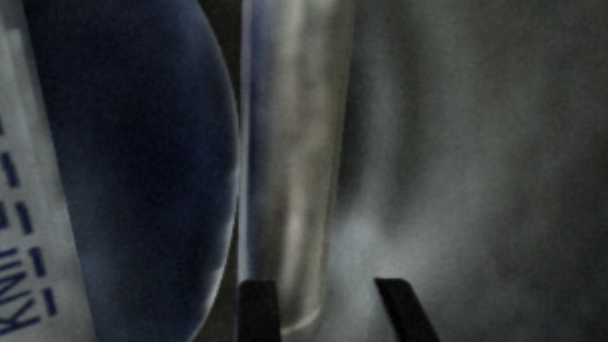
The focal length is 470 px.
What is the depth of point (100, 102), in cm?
8.1
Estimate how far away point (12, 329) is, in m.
0.09
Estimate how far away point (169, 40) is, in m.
0.08
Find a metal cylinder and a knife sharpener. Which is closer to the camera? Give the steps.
Metal cylinder: at (277, 219), depth ≈ 9.8 cm
Knife sharpener: at (26, 179), depth ≈ 7.8 cm
Compare the depths: 7.8 < 9.8
Answer: knife sharpener
